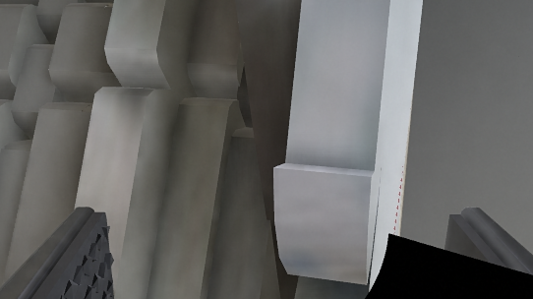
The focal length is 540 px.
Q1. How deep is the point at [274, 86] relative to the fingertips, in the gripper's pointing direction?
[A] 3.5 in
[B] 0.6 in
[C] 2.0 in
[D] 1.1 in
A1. D

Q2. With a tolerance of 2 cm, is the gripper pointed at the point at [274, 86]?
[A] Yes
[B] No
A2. B

